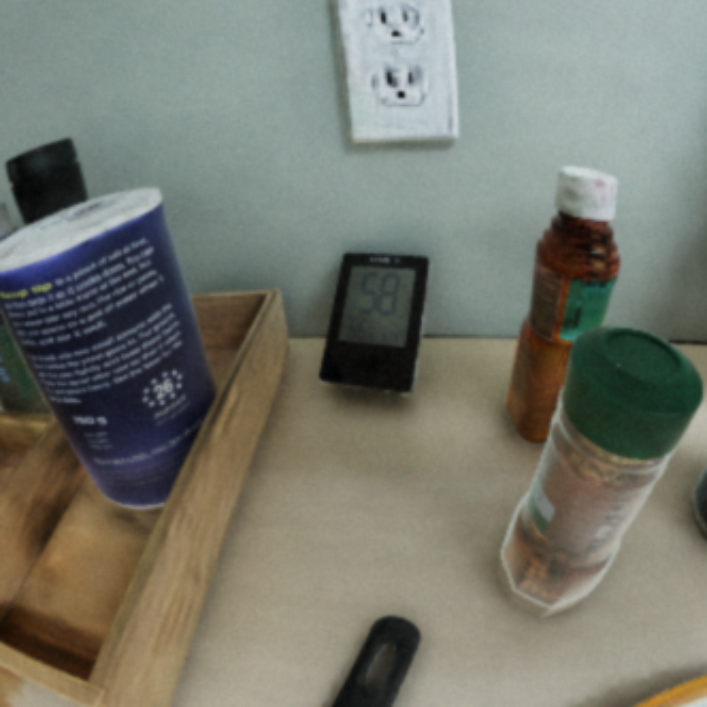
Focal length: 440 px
Does the green capped jar at <580, 495> appear closer to the camera than the dark blue salt canister at <101, 335> in this picture? Write 1 for yes and 0 for no.
1
Does the spot at pixel <280, 245> appear closer to the camera than the spot at pixel <348, 633> in this picture? Write 1 for yes and 0 for no.
0
Does the spot at pixel <209, 492> appear closer to the camera than the spot at pixel <671, 275> in this picture? Write 1 for yes and 0 for no.
1
Does the spot at pixel <307, 286> appear closer to the camera than the spot at pixel <341, 422> in this picture? Write 1 for yes and 0 for no.
0
From the viewpoint of this shot, is the spot at pixel <18, 11> under 18 inches away? Write 1 for yes and 0 for no.
1
Determine the distance from the dark blue salt canister at <101, 335> to the green capped jar at <580, 495>. Answer in inches. Just the number.
6.7
Straight-line distance, the spot at pixel <307, 286> to the spot at pixel <209, 492>? Answer in inches. Just the number.
7.2
